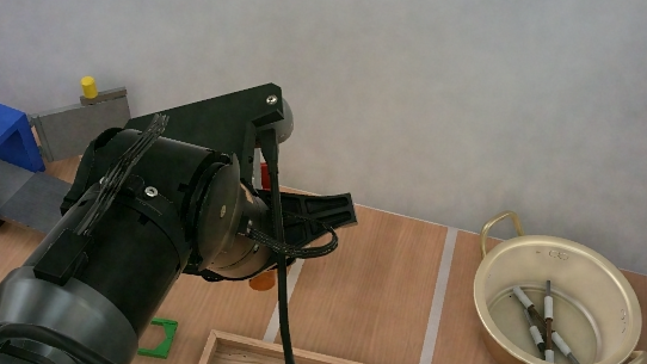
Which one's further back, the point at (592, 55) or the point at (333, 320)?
The point at (333, 320).
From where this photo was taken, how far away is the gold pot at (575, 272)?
0.777 m.
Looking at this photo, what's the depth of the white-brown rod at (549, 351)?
0.741 m.
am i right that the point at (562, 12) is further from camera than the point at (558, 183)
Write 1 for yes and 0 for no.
0
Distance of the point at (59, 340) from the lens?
0.229 m.
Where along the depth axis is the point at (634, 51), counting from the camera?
0.631 m.
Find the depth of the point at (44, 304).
0.266 m.
